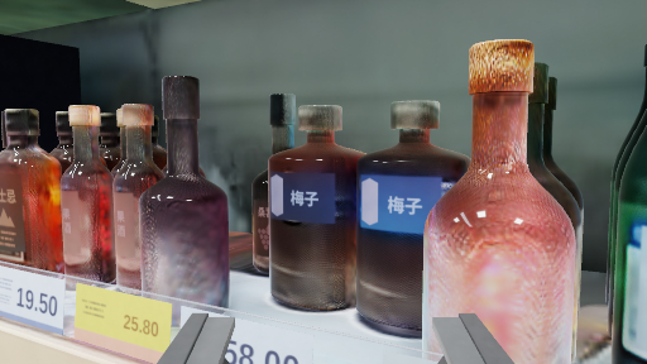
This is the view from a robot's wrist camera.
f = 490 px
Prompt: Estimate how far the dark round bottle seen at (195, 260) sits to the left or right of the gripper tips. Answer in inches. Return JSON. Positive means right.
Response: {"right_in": -4}

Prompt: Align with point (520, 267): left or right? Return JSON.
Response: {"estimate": "right"}

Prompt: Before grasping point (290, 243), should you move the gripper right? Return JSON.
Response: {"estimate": false}

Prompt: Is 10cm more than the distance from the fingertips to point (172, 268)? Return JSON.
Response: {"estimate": false}

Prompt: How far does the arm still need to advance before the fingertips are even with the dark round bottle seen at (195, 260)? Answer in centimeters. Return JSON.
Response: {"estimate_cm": 21}

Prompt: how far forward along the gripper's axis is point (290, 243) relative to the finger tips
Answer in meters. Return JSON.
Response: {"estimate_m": 0.25}

